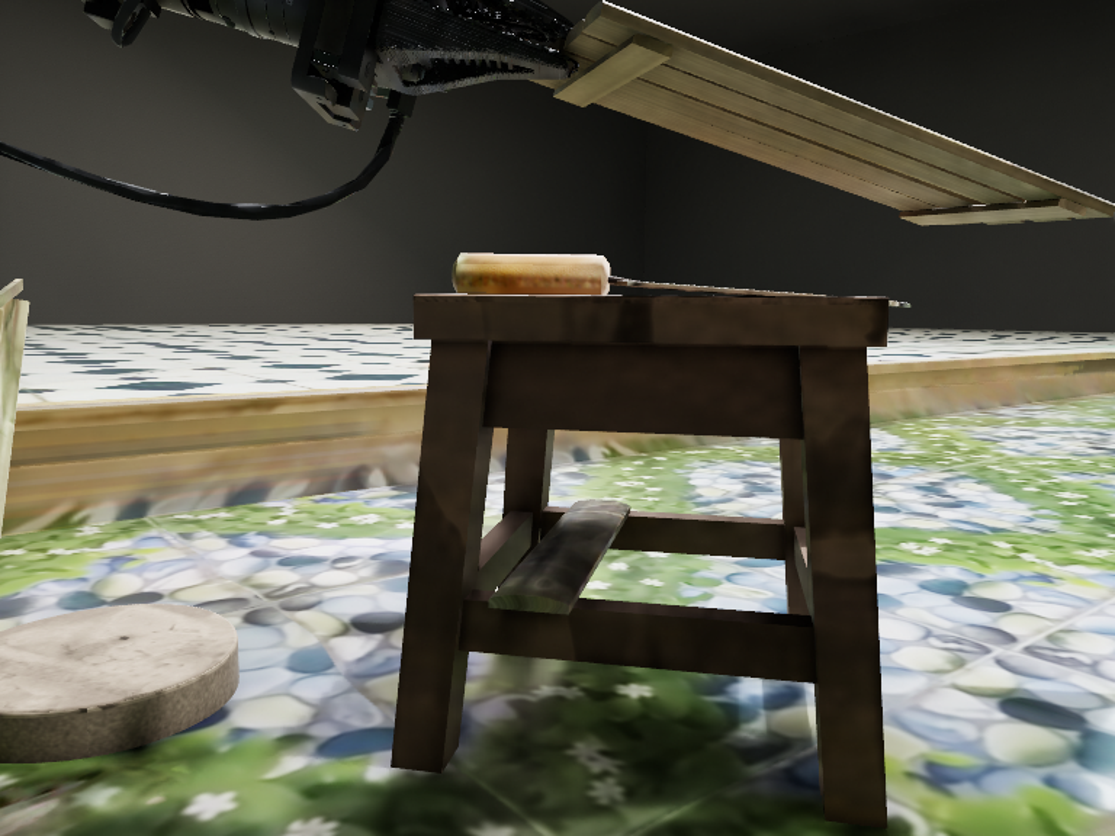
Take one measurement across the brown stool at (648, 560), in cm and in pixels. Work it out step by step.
True size: about 24.4 cm
Opposite edges: (410, 559), (876, 562)
Apparent size = sqrt((876 - 410)^2 + (562 - 559)^2) = 466 px
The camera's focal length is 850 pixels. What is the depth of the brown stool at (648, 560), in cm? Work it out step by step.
Depth = focal length * true size / apparent size = 850 * 24.4 / 466 = 44.5 cm
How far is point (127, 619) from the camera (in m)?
0.620
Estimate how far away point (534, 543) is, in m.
0.687
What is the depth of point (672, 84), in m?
0.359
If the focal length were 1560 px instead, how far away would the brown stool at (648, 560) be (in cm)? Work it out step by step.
Depth = focal length * true size / apparent size = 1560 * 24.4 / 466 = 81.7 cm
